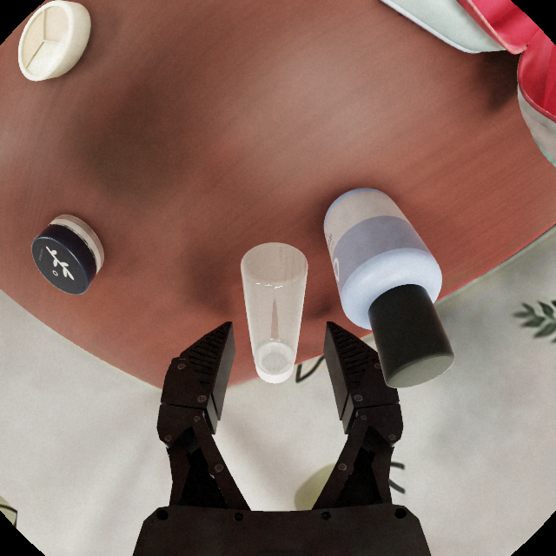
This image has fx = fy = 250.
Is the clear bottle at 287,265 more distant from the camera than 0.1 m? Yes or no?
=> yes
Where along the depth axis is the round cream jar at 95,242, counting from the camera? Measure in m. Number only.
=> 0.138
So is the blue bottle at 367,228 further from the camera than 0.04 m, would you say? Yes or no?
=> yes
Distance between the blue bottle at 367,228 and the clear bottle at 287,265 please
Measure in m. Number only.
=> 0.050
What is the distance between the camera and the spot at 56,254? Measure in m. Number only.
=> 0.116
In terms of distance to the camera, which is greater: the spot at 31,272 or the spot at 419,76?
=> spot at 31,272
Camera-to-spot at 408,379 range? Measure in m. Number only.
=> 0.072
Can you tell how far the spot at 321,173 is from the camera? Measure in m. Number only.
=> 0.118
